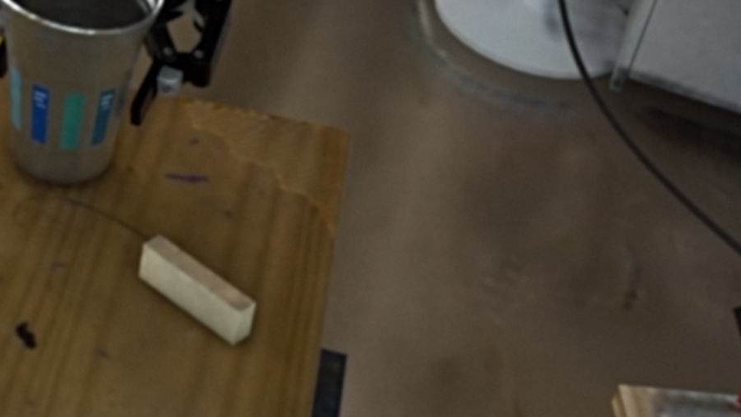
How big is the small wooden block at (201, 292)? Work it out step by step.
True span ≈ 7.8 cm
Endpoints: (143, 250), (250, 328)
Apparent span = √((250 − 143)² + (328 − 250)²) = 132 px
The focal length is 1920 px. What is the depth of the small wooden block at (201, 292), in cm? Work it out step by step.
Distance from the camera = focal length × true span / apparent span = 1920 × 7.8 / 132 = 113.5 cm
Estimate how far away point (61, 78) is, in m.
1.11
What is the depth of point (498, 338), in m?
2.63
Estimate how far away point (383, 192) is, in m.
2.85
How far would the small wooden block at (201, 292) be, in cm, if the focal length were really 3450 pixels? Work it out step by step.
Distance from the camera = focal length × true span / apparent span = 3450 × 7.8 / 132 = 203.9 cm
